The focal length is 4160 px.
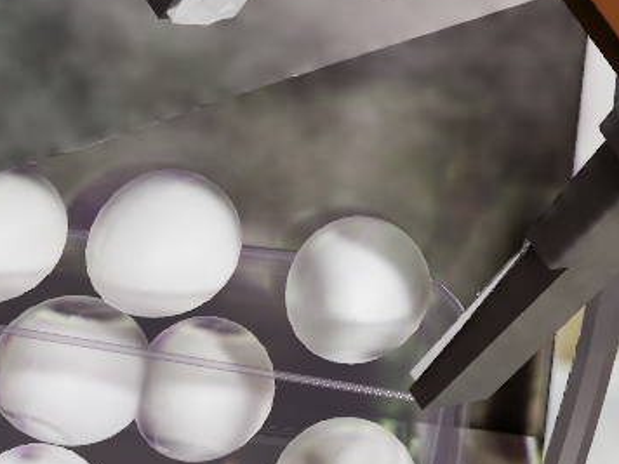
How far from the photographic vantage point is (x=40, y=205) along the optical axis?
1166 mm

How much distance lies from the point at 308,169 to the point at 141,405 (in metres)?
0.08

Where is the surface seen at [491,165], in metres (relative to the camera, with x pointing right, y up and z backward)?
(0.051, 0.019, -1.175)

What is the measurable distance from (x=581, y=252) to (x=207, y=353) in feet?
1.81

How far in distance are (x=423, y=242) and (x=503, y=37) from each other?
82 millimetres

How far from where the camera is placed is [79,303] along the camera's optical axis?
1187 mm

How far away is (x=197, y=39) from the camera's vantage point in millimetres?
1043

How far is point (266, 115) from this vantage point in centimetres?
117.4

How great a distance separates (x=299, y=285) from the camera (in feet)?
3.83

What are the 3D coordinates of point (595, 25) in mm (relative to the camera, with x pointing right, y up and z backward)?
(43, 31, -621)

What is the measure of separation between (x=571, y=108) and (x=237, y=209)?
0.351ft

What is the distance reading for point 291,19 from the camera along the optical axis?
3.461 ft

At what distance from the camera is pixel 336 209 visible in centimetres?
119.5

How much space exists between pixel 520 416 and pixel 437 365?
582 mm

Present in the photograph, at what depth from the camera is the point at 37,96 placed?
3.373ft

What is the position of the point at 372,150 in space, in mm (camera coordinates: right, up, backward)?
(18, 23, -1178)

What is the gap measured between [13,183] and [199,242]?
5.5 cm

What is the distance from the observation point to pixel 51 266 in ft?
3.85
